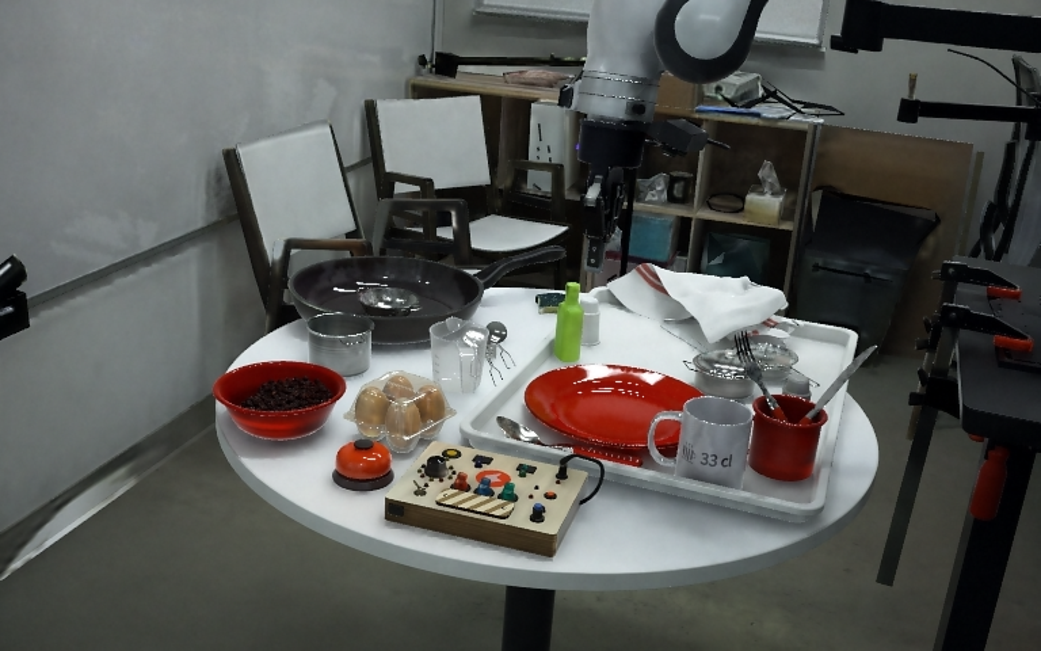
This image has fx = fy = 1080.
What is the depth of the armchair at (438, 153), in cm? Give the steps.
Actual size ~ 76.3 cm
Edge pixels: (364, 107), (570, 235)
Size in the image = sqrt((570 - 364)**2 + (235 - 107)**2) = 243 px
Distance from the camera = focal length * actual size / size in the image = 1080 * 76.3 / 243 = 339.1 cm
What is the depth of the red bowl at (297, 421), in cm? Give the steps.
Actual size ~ 14.5 cm
Edge pixels: (216, 400), (338, 400)
Size in the image = 338 - 216 = 122 px
Distance from the camera = focal length * actual size / size in the image = 1080 * 14.5 / 122 = 128.4 cm
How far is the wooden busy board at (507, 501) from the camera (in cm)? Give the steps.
Actual size ~ 20.1 cm
Edge pixels: (400, 477), (575, 516)
Size in the image = sqrt((575 - 400)**2 + (516 - 477)**2) = 179 px
Distance from the camera = focal length * actual size / size in the image = 1080 * 20.1 / 179 = 121.3 cm
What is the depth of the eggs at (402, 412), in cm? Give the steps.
Actual size ~ 10.4 cm
Edge pixels: (371, 381), (429, 439)
Size in the image = sqrt((429 - 371)**2 + (439 - 381)**2) = 82 px
Distance from the camera = focal length * actual size / size in the image = 1080 * 10.4 / 82 = 137.0 cm
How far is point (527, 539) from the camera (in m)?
1.133
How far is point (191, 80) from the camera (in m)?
2.579
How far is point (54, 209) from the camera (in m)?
2.202
